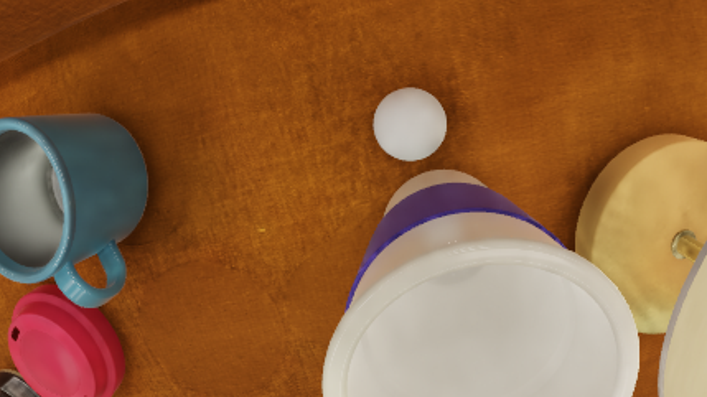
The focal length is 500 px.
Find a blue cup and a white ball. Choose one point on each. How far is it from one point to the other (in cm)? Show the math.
Blue cup: pixel (28, 219), depth ≈ 23.9 cm
White ball: pixel (412, 111), depth ≈ 23.6 cm
Difference across the image ≈ 23.0 cm
Depth difference = 23.9 − 23.6 = 0.3 cm
Straight-line distance = √(difference across the image² + depth difference²) = √(23.0² + 0.3²) = 23.0 cm
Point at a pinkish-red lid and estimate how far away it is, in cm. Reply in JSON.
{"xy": [76, 351], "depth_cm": 26.5}
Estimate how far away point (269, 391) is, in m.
0.307
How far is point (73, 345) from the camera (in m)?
0.264
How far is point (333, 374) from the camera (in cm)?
12.5
